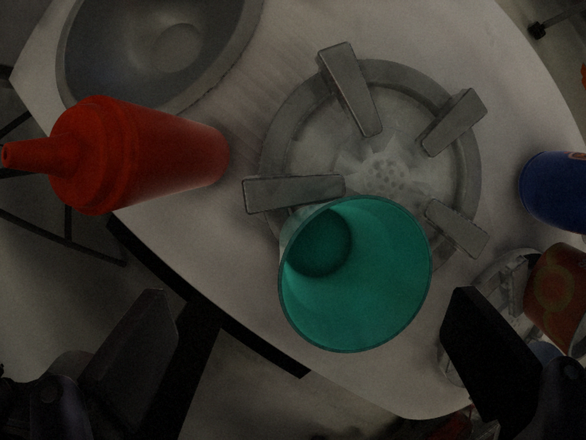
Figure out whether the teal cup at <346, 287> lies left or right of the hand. Right.
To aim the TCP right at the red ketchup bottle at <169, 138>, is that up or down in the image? Up.
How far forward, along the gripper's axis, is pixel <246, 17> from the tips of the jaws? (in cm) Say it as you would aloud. Eight centimetres.
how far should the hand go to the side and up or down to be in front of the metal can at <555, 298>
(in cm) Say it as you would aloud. Fifteen centimetres right, three centimetres down.
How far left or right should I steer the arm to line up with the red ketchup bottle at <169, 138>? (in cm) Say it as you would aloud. Five centimetres left.
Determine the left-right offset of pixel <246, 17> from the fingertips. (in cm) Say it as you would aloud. Three centimetres left.
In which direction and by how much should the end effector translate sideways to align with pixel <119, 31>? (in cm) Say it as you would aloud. Sixteen centimetres left.
